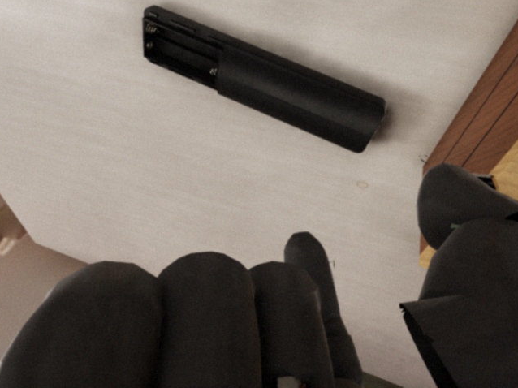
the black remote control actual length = 5.9 in.
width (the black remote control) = 1.4 in.
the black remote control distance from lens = 7.6 in.
